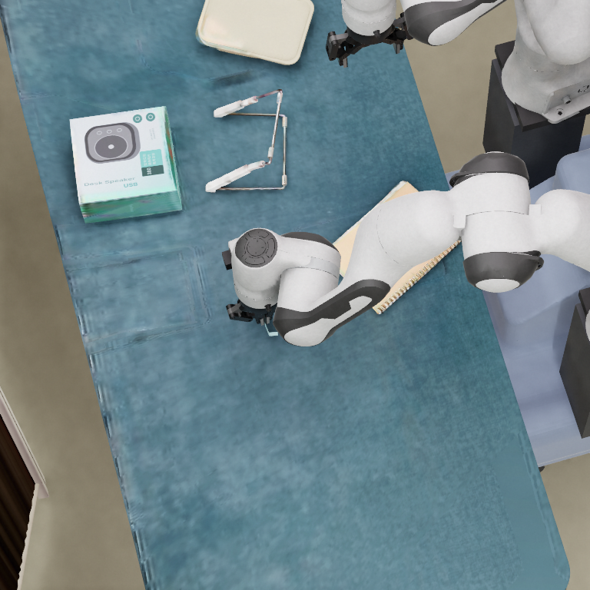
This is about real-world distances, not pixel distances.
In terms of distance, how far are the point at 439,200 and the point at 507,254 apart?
0.445 feet

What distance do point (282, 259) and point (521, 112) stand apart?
2.223ft

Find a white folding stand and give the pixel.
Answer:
(244, 170)

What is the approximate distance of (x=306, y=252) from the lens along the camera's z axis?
12.518 feet

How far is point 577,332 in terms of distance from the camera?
165.12 inches

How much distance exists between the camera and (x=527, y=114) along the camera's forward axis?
4.24m

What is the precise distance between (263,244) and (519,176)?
46.0 centimetres

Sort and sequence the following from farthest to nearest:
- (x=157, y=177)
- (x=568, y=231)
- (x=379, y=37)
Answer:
(x=157, y=177), (x=379, y=37), (x=568, y=231)

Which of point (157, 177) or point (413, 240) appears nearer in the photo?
point (413, 240)

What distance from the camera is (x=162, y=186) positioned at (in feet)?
13.57

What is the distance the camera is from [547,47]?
390.5 centimetres

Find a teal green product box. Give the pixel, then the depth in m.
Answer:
[145,171], 4.145 m

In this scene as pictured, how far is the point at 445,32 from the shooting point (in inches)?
144.37

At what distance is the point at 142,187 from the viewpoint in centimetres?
413.5

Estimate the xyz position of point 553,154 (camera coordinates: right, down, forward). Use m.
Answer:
(0.493, -0.267, 4.441)

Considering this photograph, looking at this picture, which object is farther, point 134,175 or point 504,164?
point 134,175

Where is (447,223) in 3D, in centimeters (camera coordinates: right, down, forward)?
(23.3, -10.9, 356.2)

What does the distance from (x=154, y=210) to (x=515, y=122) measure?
0.68 metres

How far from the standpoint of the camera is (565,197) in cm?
355.9
